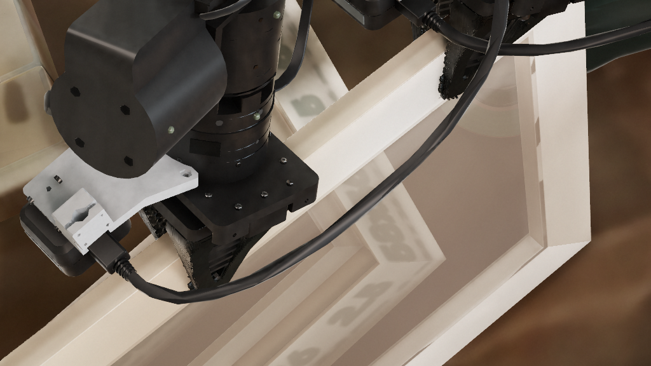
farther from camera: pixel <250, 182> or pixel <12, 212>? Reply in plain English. Pixel <12, 212>, it's more distant.
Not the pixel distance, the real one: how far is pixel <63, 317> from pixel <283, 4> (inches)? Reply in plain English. roughly 8.1 inches
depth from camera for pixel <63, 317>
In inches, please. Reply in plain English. It's 36.7 inches away.
